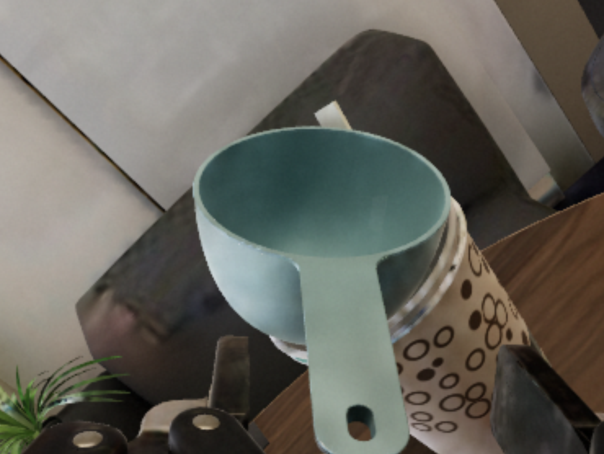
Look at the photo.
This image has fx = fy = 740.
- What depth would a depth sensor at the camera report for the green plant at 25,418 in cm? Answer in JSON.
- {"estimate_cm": 144}
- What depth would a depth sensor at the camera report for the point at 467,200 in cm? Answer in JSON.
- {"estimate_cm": 166}
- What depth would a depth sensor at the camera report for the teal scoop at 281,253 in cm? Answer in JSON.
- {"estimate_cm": 23}
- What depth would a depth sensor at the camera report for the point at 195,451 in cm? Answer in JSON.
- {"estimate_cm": 11}
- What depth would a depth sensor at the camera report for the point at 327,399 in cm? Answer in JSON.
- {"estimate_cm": 19}
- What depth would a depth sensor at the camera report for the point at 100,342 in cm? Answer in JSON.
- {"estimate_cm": 150}
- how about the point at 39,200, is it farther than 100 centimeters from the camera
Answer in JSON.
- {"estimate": true}
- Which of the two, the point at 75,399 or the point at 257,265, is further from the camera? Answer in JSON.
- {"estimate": "point at 75,399"}
